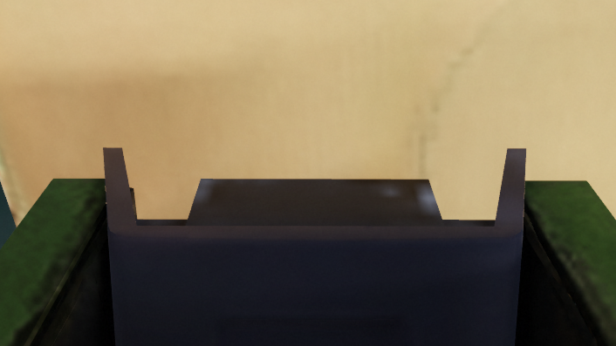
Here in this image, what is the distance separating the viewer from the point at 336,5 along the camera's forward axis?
124 mm

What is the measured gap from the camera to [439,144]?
13.7 cm

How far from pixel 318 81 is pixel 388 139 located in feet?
0.063

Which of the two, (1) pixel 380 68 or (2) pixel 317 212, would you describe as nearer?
(2) pixel 317 212

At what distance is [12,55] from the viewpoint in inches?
5.12

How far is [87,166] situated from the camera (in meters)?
0.142

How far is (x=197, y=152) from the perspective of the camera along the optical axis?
0.457 feet

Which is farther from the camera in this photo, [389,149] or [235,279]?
[389,149]

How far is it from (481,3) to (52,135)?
0.089 meters

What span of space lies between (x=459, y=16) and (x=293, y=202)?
0.073 metres

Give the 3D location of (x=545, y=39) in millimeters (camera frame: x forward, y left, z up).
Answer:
(126, -45, 25)

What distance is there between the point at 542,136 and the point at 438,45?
0.098 feet

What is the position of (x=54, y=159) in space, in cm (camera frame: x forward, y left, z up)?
(14.1, 5.4, 0.3)

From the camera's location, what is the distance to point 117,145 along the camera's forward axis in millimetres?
139

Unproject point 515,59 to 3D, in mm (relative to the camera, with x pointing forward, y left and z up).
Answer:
(128, -40, 22)

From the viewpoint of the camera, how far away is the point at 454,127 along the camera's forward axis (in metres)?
0.135

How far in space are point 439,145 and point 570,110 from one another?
27 mm

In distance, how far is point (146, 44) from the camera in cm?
12.8

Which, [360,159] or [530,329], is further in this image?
[360,159]

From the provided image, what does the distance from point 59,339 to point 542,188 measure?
0.045 m

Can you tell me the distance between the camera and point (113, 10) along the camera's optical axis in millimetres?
125
